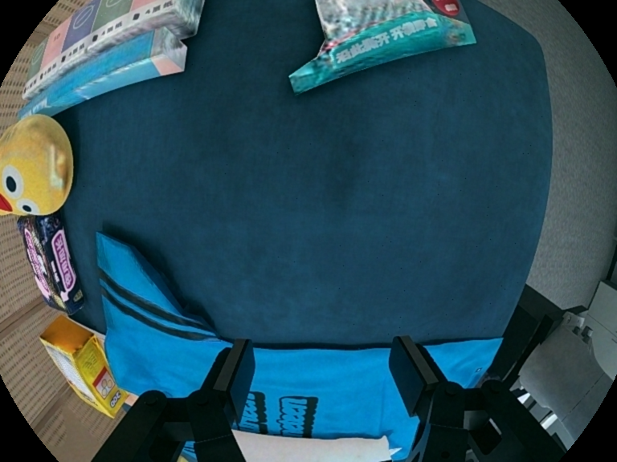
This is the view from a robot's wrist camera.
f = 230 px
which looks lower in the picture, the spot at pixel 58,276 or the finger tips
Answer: In the picture, the finger tips appear lower than the spot at pixel 58,276.
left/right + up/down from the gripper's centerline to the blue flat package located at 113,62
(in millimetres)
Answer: 167 mm left and 195 mm up to line up with the blue flat package located at 113,62.
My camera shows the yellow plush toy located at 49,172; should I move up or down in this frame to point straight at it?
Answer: Up.
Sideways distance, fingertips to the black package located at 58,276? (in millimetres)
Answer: 328 mm left, more or less.
